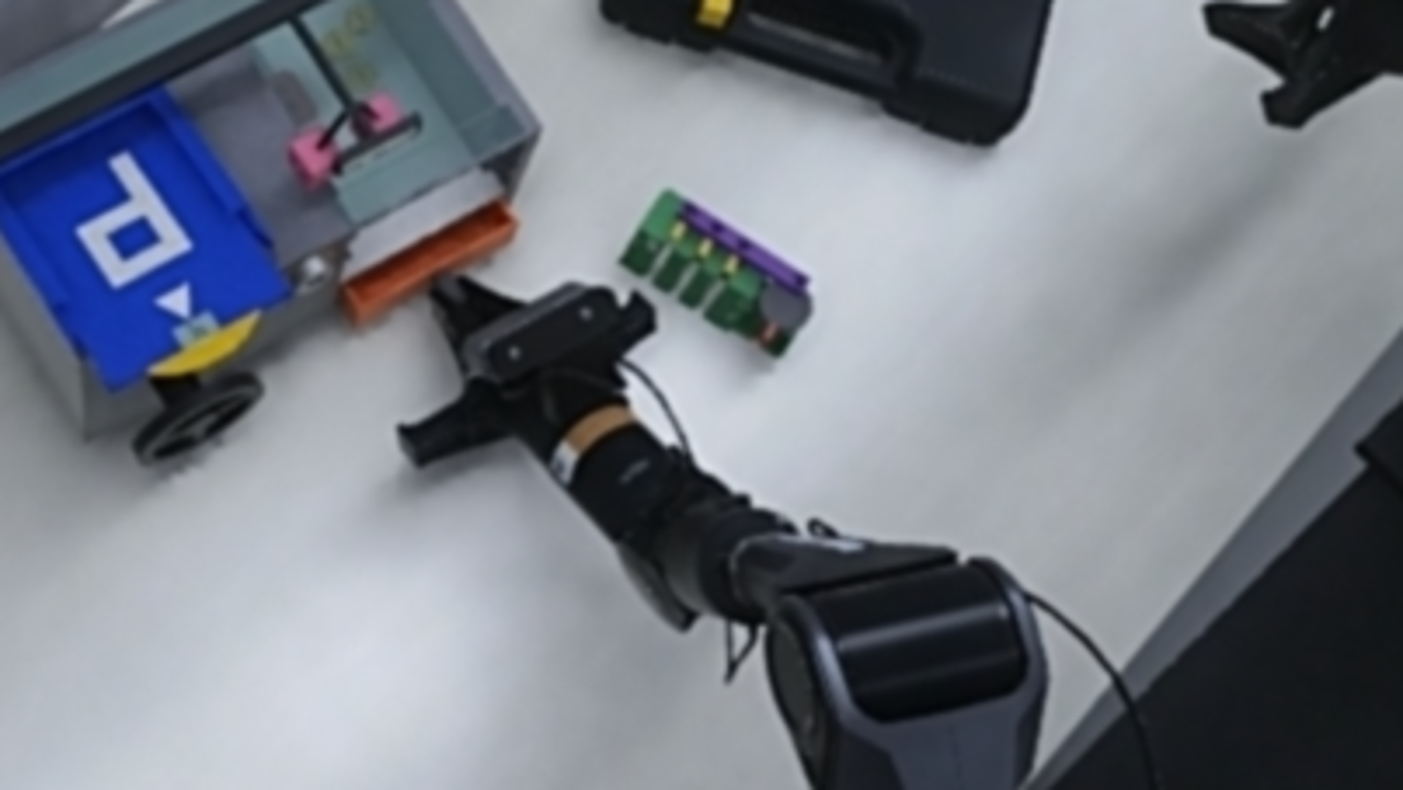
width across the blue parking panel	9 cm.
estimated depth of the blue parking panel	113 cm.
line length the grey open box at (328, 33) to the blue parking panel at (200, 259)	16 cm.
